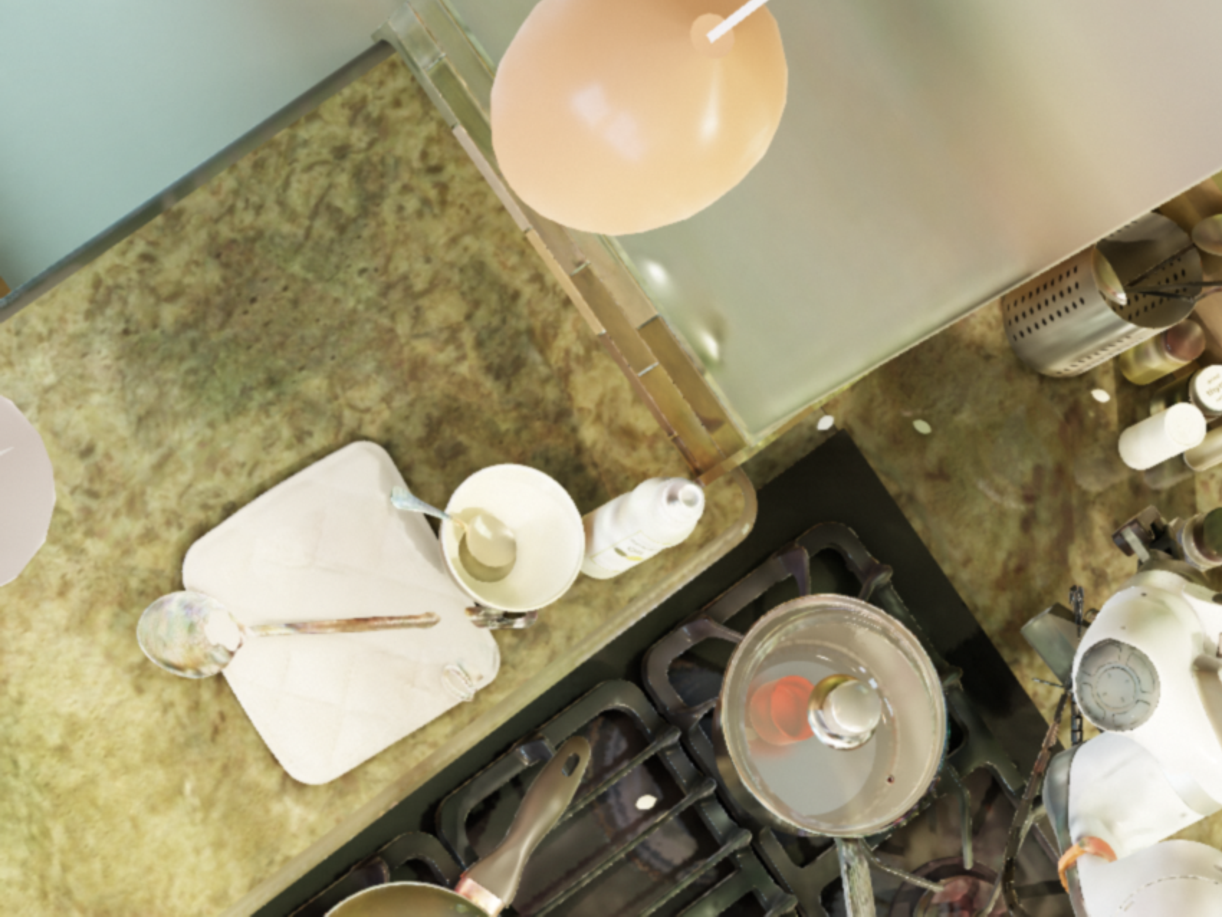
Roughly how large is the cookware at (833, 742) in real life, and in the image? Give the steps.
Real span ≈ 19.3 cm
Edges: (833, 593), (833, 837)
Span in the image = 837 − 593 = 244 px
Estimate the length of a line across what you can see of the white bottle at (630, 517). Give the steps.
Real span ≈ 5.2 cm
Edges: (619, 496), (651, 557)
Span in the image = √((651 − 619)² + (557 − 496)²) = 69 px
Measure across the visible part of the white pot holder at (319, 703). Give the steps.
Real span ≈ 21.1 cm
Edges: (266, 493), (403, 735)
Span in the image = √((403 − 266)² + (735 − 493)²) = 278 px
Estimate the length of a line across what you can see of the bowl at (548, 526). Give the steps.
Real span ≈ 11.1 cm
Edges: (511, 464), (511, 610)
Span in the image = 610 − 464 = 146 px
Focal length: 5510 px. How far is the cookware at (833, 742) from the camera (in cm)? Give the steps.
Distance = focal length × real span / span in the image = 5510 × 19.3 / 244 = 435.8 cm
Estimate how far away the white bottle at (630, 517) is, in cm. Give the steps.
Distance = focal length × real span / span in the image = 5510 × 5.2 / 69 = 415.2 cm
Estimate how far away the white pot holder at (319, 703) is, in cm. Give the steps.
Distance = focal length × real span / span in the image = 5510 × 21.1 / 278 = 418.2 cm
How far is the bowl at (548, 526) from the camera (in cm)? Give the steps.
Distance = focal length × real span / span in the image = 5510 × 11.1 / 146 = 418.9 cm
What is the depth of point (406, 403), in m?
4.224
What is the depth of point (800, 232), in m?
3.948
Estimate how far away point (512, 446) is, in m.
4.249
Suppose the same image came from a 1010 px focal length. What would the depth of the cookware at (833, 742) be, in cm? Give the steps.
Distance = focal length × real span / span in the image = 1010 × 19.3 / 244 = 79.9 cm
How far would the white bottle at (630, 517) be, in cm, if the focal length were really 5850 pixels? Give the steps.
Distance = focal length × real span / span in the image = 5850 × 5.2 / 69 = 440.9 cm
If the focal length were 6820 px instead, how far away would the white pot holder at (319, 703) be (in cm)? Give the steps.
Distance = focal length × real span / span in the image = 6820 × 21.1 / 278 = 517.6 cm
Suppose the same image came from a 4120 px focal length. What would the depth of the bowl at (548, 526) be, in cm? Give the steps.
Distance = focal length × real span / span in the image = 4120 × 11.1 / 146 = 313.2 cm
